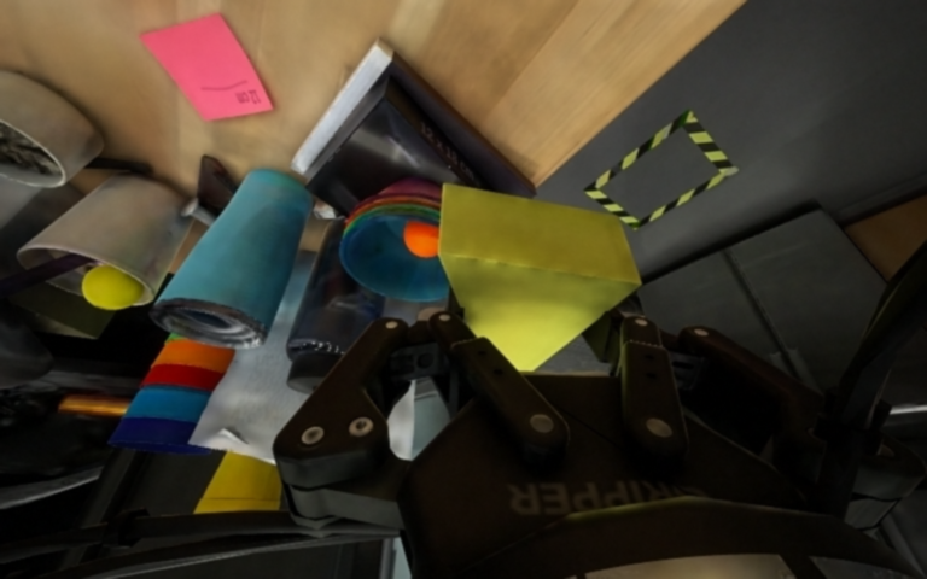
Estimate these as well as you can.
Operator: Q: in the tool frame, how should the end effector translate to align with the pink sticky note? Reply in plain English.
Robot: The planar move that aligns the end effector with the pink sticky note is 25.3 cm left and 12.6 cm up.
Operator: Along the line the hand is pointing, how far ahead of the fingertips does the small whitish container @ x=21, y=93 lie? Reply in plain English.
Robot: The forward offset of the small whitish container @ x=21, y=93 from the gripper's fingertips along the gripper's pointing direction is 16.6 cm.
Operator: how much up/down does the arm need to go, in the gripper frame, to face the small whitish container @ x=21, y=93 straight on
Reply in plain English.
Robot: In the tool frame, the up-or-down offset from the tool line to the small whitish container @ x=21, y=93 is 10.7 cm up.
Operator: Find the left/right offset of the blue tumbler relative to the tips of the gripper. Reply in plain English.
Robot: Seen from the wrist camera, the blue tumbler is offset from the fingertips by 22.1 cm left.
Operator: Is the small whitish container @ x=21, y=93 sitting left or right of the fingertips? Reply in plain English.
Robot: With respect to the fingers, the small whitish container @ x=21, y=93 is located on the left.
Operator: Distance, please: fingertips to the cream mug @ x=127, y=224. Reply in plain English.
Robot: The separation between the fingertips and the cream mug @ x=127, y=224 measures 40.4 cm.
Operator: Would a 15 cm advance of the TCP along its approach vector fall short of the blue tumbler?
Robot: Nope.
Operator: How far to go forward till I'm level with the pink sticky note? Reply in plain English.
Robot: The approach-axis offset between the TCP and the pink sticky note is 17.4 cm.
